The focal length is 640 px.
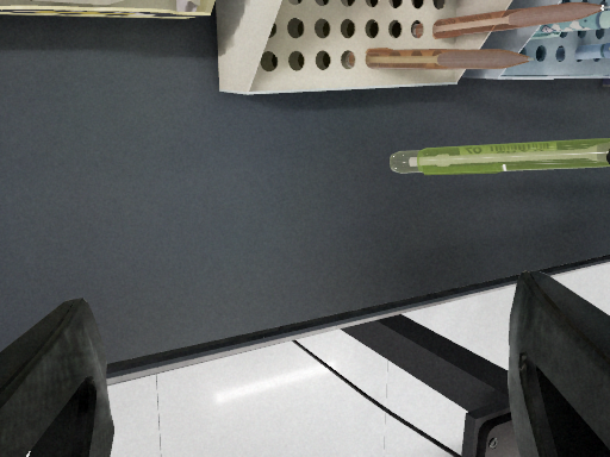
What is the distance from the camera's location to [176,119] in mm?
364

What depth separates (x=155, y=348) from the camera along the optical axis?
1.279 feet

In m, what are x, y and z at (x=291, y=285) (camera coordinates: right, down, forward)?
(-0.009, 0.038, 0.433)

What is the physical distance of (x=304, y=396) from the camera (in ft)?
6.63

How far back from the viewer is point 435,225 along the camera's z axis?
0.49 m

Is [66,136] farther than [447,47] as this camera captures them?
No

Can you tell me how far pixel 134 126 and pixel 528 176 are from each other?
33.9 centimetres

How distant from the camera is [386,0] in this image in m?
0.38

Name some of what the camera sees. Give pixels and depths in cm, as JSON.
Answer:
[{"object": "brown pencil", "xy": [381, 58], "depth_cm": 37.2}, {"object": "green mechanical pencil", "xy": [437, 158], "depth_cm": 26.8}, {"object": "blue pen", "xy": [592, 54], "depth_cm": 47.2}, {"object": "reddish-brown pencil", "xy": [518, 22], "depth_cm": 35.7}]

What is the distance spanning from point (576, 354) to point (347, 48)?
0.32 meters

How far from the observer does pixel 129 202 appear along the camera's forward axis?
0.36 m

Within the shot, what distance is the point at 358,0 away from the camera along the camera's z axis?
0.37m

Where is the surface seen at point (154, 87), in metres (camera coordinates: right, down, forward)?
(-0.084, -0.078, 0.353)

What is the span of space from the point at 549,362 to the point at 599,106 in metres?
0.55

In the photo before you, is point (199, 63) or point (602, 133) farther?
point (602, 133)

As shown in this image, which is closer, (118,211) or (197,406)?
(118,211)

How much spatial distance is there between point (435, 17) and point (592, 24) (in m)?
0.10

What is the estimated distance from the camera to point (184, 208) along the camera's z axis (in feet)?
1.24
